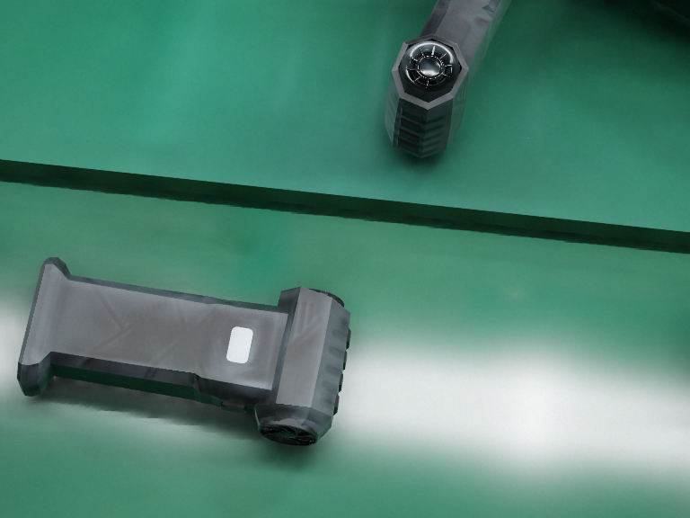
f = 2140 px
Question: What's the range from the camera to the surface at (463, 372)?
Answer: About 1070 mm

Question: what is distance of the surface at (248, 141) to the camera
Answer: About 1095 mm

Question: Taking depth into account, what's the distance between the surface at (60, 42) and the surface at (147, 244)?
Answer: About 117 mm

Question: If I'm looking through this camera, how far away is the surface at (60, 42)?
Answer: About 1114 mm

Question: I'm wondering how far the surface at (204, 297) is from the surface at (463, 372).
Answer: About 135 mm

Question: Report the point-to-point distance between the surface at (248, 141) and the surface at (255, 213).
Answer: About 37 mm

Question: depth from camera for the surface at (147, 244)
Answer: About 1091 mm

